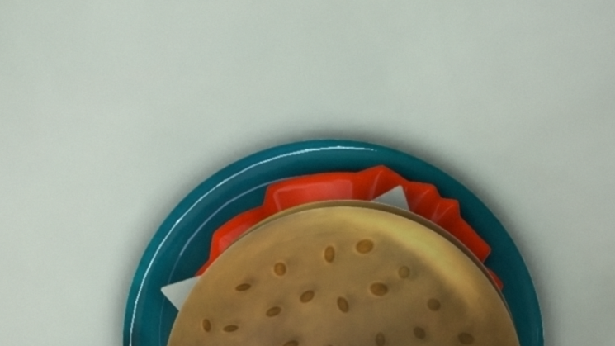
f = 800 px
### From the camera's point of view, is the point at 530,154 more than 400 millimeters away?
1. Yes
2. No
2

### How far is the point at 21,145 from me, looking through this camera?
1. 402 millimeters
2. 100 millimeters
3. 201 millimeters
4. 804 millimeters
3

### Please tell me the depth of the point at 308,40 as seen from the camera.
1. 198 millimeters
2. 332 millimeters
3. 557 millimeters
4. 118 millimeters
1

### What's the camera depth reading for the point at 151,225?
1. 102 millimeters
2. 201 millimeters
2

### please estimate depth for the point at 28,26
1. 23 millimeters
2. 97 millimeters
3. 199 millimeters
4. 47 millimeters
3

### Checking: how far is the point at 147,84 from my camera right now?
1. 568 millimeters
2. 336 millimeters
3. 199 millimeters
3

